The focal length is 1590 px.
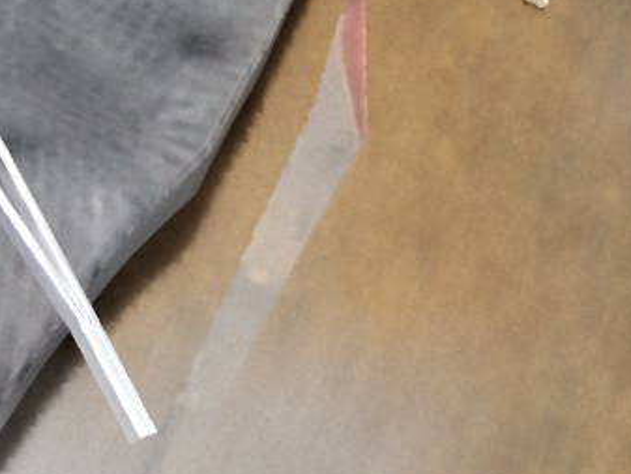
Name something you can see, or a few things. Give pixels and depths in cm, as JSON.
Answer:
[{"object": "silver tweezers", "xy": [36, 253], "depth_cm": 23.5}]

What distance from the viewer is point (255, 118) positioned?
307 millimetres

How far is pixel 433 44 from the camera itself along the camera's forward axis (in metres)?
0.322

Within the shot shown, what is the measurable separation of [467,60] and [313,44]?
0.032 m

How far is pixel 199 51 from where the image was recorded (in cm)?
26.2

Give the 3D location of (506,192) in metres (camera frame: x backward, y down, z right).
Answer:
(-0.318, -0.009, 0.038)

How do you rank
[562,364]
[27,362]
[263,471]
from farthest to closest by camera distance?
1. [562,364]
2. [263,471]
3. [27,362]

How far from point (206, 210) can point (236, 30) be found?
0.147 ft

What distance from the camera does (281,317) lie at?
29.8cm

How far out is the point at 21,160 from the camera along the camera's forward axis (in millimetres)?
246

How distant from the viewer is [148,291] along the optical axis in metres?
0.292

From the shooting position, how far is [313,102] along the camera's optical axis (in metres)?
0.311

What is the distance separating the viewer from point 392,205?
310 millimetres

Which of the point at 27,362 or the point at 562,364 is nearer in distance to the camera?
the point at 27,362

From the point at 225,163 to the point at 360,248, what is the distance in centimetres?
3.0

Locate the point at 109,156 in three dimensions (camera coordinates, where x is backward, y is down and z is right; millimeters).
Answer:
(-250, -13, -33)

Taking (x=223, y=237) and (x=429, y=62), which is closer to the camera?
(x=223, y=237)
